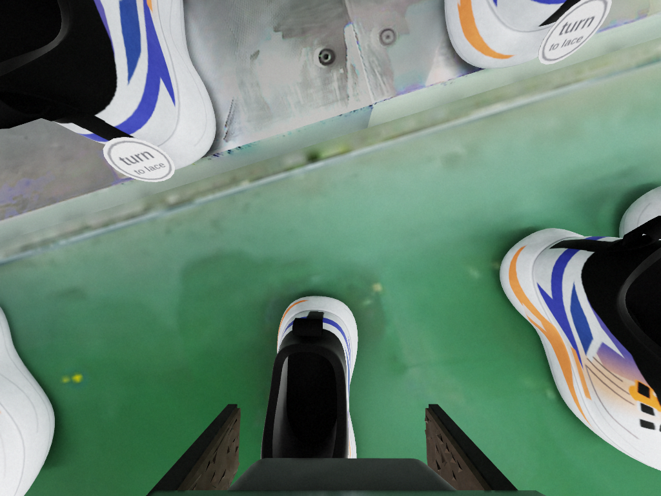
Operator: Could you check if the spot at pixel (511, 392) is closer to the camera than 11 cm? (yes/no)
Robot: No
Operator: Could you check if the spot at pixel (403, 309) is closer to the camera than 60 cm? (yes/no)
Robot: Yes
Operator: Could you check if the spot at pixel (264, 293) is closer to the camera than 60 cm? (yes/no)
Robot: Yes
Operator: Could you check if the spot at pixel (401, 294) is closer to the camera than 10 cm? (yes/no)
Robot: No
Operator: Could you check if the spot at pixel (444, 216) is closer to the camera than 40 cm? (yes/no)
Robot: Yes
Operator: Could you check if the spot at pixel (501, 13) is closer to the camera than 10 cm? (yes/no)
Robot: No
